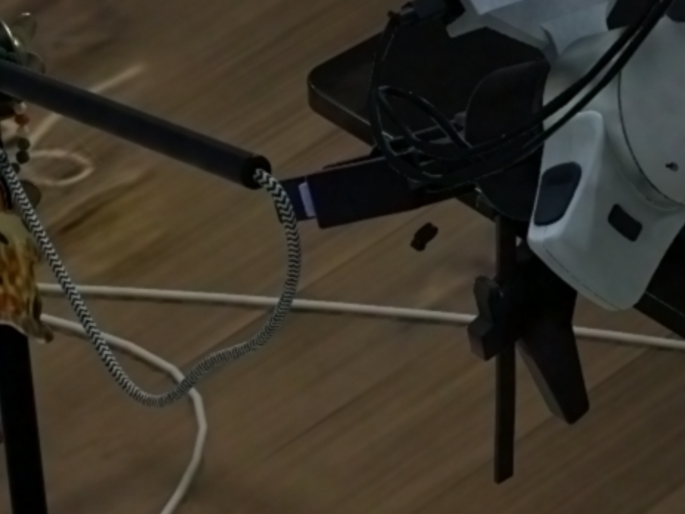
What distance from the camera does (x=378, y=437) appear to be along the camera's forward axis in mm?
3667

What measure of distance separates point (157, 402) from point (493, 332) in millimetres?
628

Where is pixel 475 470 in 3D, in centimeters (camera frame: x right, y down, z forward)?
(12.0, 19.1, 362.4)

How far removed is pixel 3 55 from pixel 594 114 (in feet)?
1.006

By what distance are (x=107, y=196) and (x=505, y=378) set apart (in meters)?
1.476

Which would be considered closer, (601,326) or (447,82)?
(447,82)

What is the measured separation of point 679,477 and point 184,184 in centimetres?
65.8

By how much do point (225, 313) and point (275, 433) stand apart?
18.8cm

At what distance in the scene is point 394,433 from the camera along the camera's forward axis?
12.044 ft

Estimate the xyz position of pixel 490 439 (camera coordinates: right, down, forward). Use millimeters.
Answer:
(134, 165, 3658)

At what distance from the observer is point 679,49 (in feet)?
5.980

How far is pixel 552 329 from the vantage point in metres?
2.548

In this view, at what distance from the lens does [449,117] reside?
2.570 m

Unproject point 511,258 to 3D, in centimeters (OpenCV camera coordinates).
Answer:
(10.4, 0.1, 250.0)

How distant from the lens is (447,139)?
6.353 ft

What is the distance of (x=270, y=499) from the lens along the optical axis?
3.604 metres

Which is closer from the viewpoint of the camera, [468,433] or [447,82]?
[447,82]

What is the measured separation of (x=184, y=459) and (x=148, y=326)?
0.202 meters

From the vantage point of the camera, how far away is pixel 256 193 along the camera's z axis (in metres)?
3.977

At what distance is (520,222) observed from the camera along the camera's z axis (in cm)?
248.8
